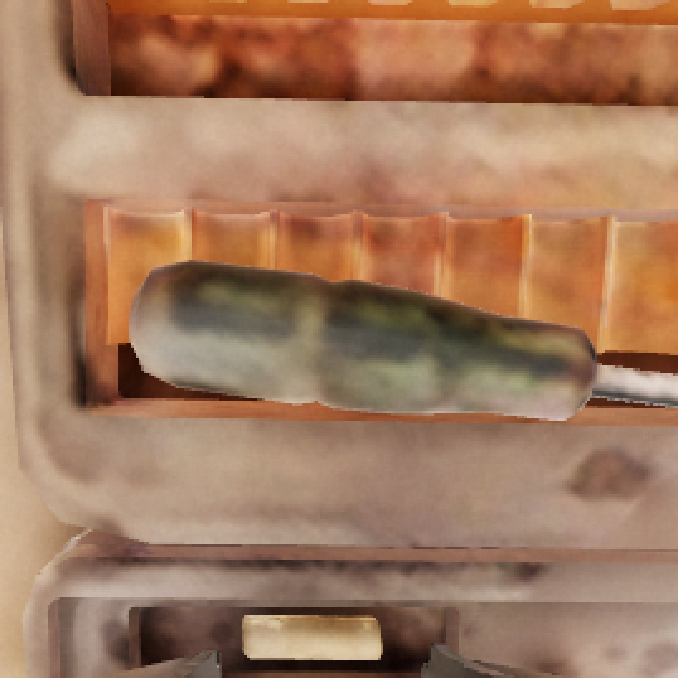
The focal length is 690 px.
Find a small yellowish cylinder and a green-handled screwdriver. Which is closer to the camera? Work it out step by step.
Small yellowish cylinder: pixel (336, 636), depth: about 13.5 cm
Green-handled screwdriver: pixel (212, 326), depth: about 9.6 cm
Comparison: 9.6 < 13.5
Closer to the camera: green-handled screwdriver
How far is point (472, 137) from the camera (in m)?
0.103
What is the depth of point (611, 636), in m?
0.132
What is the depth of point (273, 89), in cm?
12.2
